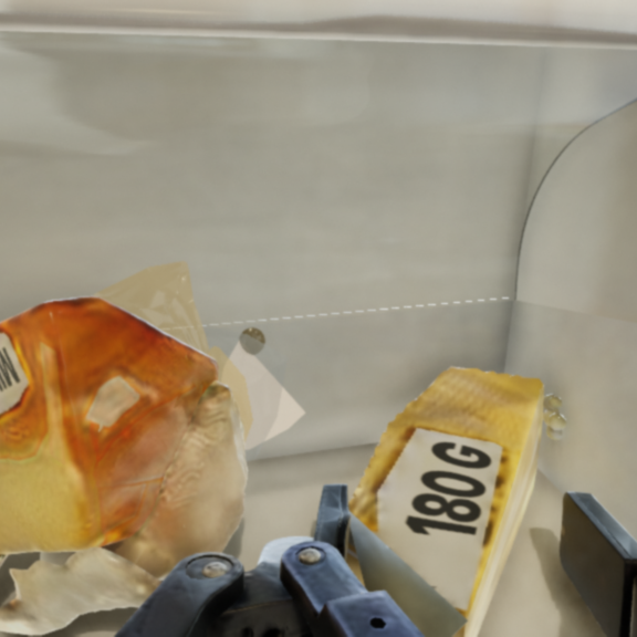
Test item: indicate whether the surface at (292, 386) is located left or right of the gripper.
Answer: left
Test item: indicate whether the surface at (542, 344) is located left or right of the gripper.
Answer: right
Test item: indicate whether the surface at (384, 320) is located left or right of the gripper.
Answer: left
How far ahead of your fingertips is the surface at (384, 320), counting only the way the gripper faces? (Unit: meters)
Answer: 0.044
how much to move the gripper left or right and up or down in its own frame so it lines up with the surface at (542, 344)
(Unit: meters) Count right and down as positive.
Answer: [0.038, -0.044]
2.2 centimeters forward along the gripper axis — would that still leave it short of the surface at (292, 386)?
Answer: yes
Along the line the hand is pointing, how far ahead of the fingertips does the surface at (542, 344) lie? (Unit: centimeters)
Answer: 4.0
